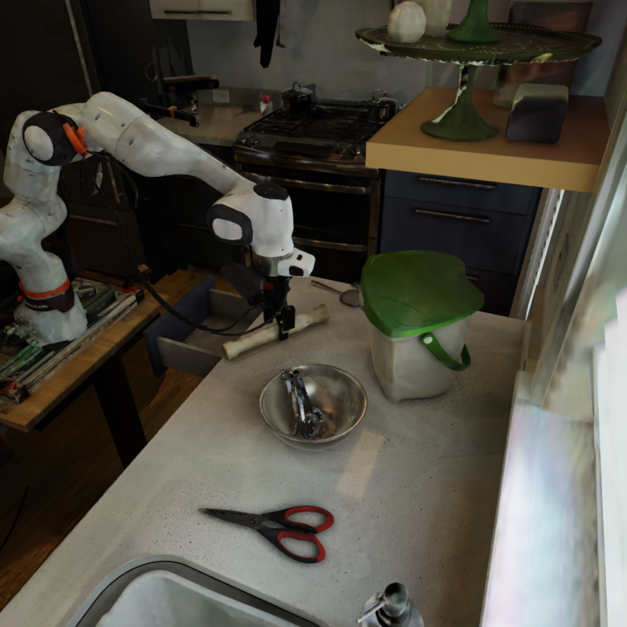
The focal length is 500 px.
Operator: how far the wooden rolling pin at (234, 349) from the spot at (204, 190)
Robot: 1850mm
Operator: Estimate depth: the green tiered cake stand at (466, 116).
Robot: 714mm
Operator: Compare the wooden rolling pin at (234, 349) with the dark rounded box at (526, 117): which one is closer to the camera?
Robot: the dark rounded box
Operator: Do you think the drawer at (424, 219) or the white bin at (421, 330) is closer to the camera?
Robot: the white bin
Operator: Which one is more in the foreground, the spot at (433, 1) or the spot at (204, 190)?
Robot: the spot at (433, 1)
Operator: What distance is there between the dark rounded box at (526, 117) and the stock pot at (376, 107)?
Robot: 1986mm
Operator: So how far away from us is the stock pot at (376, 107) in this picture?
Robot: 2504mm
